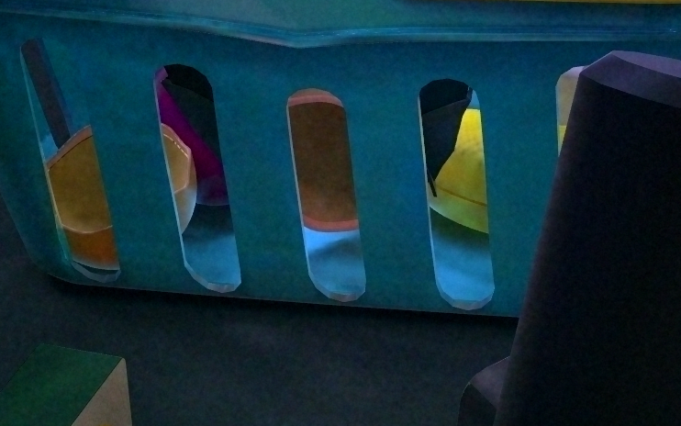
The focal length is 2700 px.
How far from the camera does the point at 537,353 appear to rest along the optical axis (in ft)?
0.82

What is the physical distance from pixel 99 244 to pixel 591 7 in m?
0.16

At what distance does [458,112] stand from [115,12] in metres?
0.10

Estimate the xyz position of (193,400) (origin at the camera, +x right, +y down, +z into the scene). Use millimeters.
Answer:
(-36, 46, 661)

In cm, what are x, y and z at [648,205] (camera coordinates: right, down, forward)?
(2.8, -0.1, 24.2)

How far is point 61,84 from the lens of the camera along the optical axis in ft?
2.46

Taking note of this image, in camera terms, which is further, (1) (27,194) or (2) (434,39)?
(1) (27,194)

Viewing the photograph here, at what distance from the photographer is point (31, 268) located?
2.353 feet

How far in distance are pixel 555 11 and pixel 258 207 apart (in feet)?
0.35

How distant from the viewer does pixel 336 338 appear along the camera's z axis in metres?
0.68

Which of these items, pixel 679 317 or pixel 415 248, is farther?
pixel 415 248

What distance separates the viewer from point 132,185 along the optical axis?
0.67 meters

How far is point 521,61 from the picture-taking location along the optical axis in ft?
2.02

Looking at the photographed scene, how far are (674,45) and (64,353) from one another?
155 millimetres

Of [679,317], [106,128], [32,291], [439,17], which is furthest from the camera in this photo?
[32,291]

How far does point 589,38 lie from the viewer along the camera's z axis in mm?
592

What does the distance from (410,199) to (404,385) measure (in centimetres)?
4.7

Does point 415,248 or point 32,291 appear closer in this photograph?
point 415,248

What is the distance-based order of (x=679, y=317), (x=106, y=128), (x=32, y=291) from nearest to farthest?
1. (x=679, y=317)
2. (x=106, y=128)
3. (x=32, y=291)

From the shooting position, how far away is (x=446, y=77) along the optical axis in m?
0.62

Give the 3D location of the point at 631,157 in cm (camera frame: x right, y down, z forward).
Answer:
(2.6, -0.5, 24.3)

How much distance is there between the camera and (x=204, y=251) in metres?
0.71

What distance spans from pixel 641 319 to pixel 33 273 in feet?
1.59
